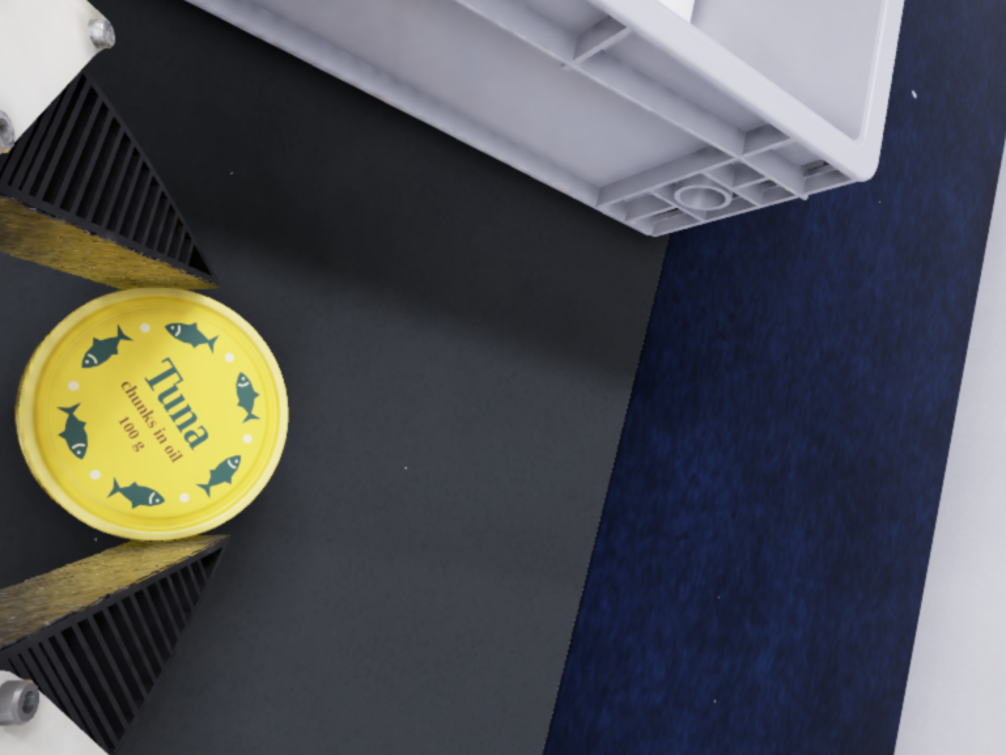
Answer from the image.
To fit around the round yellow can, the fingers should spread 71mm.
